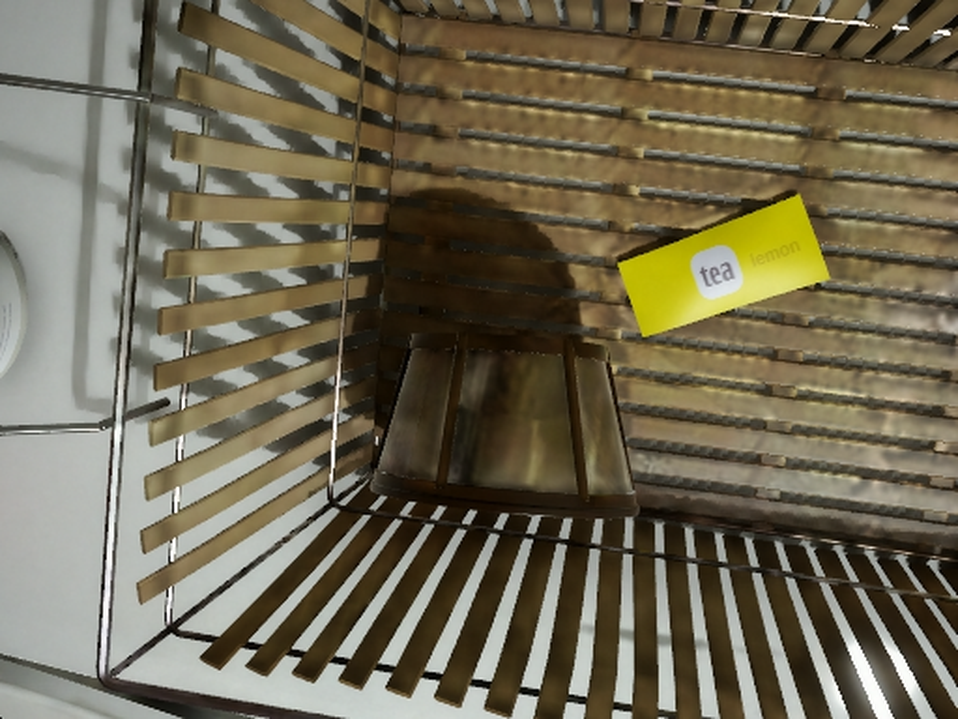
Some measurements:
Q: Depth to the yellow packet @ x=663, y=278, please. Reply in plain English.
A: 0.339 m.
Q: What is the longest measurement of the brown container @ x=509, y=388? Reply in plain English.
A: Roughly 0.075 m.
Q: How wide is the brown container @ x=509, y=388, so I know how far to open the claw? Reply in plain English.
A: 0.052 m
